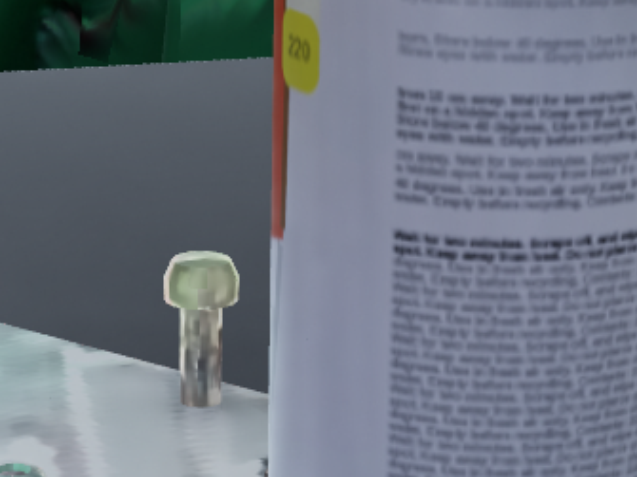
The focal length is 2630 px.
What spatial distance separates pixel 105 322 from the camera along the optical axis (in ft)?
1.944

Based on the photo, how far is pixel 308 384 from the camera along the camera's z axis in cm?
31.0

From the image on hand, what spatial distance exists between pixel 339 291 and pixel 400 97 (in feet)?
0.082

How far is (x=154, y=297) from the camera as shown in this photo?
612 mm

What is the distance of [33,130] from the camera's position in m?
0.771

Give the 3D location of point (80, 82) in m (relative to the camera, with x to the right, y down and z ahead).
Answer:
(-0.075, -0.049, 0.834)

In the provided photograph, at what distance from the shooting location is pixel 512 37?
0.287 m

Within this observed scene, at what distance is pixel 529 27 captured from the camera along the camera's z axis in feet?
0.941

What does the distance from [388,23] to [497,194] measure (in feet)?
0.074

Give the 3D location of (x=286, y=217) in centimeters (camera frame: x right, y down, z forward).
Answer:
(-0.4, -0.2, 31.0)

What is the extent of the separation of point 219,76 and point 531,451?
1.818 feet

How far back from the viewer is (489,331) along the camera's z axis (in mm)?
296

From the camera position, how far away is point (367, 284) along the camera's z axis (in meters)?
0.300

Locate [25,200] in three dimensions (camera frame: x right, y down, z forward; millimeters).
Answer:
(-77, -10, 694)

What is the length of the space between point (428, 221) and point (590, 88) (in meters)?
0.023

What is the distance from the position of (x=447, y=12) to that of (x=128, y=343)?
0.300m

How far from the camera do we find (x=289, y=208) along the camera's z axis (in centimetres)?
30.8

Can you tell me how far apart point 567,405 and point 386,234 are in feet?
0.094
